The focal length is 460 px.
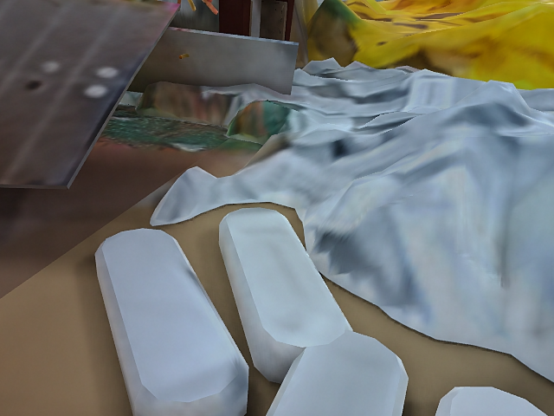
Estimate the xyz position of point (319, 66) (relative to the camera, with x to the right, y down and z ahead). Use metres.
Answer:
(0.030, -0.100, 0.329)

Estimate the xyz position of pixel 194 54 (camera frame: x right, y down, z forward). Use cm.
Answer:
(-3.8, -7.1, 21.5)

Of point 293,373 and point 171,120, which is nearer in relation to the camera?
point 293,373

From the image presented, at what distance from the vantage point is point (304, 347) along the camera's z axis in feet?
0.27

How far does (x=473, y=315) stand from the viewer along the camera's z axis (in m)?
0.10

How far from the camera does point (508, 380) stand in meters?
0.09

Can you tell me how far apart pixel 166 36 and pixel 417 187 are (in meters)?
0.15

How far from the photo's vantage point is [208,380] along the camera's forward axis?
7.3 centimetres

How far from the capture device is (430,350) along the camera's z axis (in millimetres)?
96

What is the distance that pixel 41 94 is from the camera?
0.12 meters

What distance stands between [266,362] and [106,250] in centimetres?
4.6

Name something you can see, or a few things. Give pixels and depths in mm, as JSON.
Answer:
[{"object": "white elongated block", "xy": [284, 302], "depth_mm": 92}]

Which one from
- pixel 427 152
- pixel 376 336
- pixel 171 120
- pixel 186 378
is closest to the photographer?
pixel 186 378

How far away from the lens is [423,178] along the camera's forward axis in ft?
0.38

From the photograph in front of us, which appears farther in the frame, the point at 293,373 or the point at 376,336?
the point at 376,336

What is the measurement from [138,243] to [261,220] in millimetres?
32

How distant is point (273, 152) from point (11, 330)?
0.322ft

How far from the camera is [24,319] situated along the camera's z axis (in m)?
0.09
